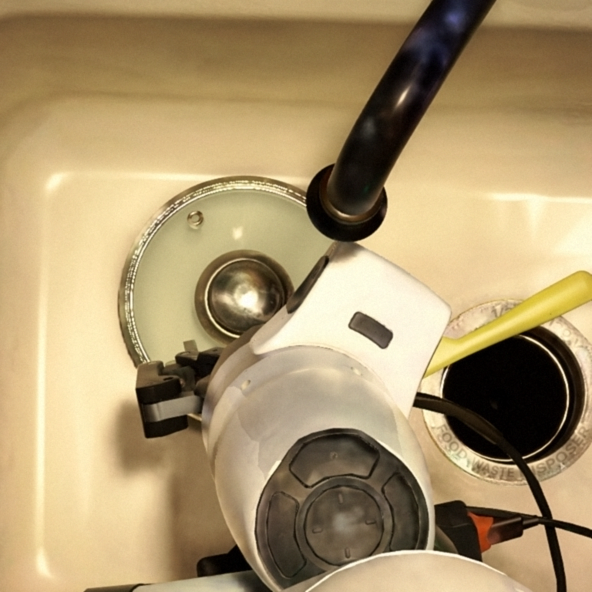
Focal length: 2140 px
Can you tell if the faucet spout at pixel <377, 130> is closer to the camera than the yellow utensil at pixel <560, 292>? Return a boolean. true
Along the viewing direction, how far away is pixel <588, 395>? Answer in a sentence. Pixel <588, 395> sits about 132 cm away.
Which one is deeper in the image, pixel <383, 548> or pixel <92, 38>? Answer in a sentence. It's pixel <92, 38>.
Give the depth of pixel <545, 146> relative to the camera. Tell me briefly. About 132 cm from the camera.
Find the real distance, not the image one, between pixel <92, 38> and the faucet spout at pixel <377, 130>. Tell me briefly. approx 37 cm
what is distance of pixel <423, 209> to the camera
Answer in a sentence. I'd estimate 133 cm.
